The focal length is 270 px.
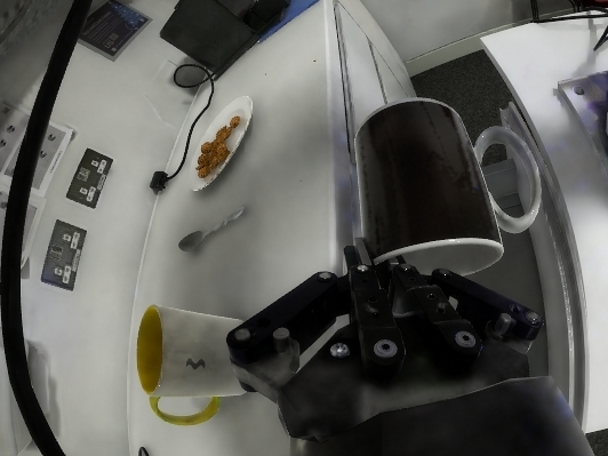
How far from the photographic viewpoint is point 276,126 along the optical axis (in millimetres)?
352

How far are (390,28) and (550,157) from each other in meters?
1.34

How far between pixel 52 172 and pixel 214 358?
2.089 feet

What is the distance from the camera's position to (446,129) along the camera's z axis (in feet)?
0.45

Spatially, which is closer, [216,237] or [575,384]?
[575,384]

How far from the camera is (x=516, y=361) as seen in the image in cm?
6.2

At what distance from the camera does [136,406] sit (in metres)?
0.42

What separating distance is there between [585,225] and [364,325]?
304mm

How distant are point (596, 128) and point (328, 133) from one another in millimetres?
339

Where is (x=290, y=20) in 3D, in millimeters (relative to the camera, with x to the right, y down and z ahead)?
(-35, -499, 515)

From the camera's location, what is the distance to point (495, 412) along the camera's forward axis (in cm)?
2.8

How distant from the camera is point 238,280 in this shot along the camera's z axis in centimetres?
29.1

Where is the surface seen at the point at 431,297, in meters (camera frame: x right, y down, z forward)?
(0.049, 0.027, 0.093)

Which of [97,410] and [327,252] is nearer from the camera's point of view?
[327,252]

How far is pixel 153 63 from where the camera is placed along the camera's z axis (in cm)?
71.9

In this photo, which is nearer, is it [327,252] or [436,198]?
[436,198]

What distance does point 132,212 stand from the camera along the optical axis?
0.61 m
